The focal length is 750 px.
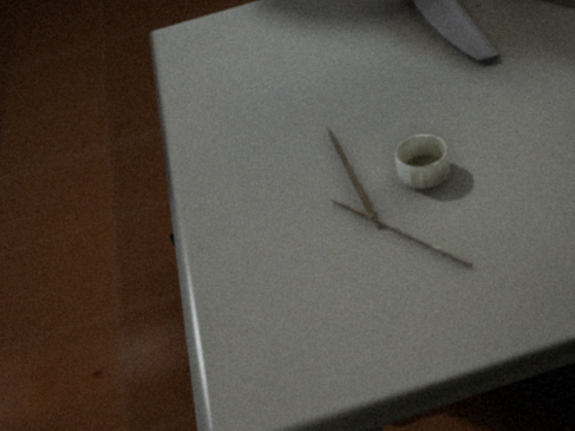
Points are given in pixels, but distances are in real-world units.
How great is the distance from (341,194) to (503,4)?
233mm

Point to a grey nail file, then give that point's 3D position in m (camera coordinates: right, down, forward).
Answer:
(466, 43), at (0.129, -0.124, 0.533)

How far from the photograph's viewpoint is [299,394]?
14.01 inches

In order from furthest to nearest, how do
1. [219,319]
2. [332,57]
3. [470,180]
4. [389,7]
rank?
[389,7]
[332,57]
[470,180]
[219,319]

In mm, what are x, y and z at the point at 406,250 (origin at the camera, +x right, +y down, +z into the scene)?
(65, 19, 407)

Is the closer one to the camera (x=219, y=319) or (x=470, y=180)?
(x=219, y=319)

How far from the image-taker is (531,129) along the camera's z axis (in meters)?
0.457

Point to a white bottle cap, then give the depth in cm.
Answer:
[432,157], 45.5 cm

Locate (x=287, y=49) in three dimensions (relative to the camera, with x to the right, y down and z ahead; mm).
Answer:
(0, -131, 589)

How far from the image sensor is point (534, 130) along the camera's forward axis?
456 mm

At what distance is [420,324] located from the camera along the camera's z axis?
37.0 centimetres

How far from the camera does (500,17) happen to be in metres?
0.557

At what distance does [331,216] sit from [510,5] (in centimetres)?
25.1

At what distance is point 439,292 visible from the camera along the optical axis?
15.02 inches

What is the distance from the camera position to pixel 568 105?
46.6cm

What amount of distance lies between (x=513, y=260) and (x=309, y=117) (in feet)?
0.618

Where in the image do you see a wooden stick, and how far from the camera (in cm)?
(361, 195), 43.8 cm

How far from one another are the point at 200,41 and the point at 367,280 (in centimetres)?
31.4

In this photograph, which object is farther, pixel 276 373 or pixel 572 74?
pixel 572 74

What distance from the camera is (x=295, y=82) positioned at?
0.552 meters
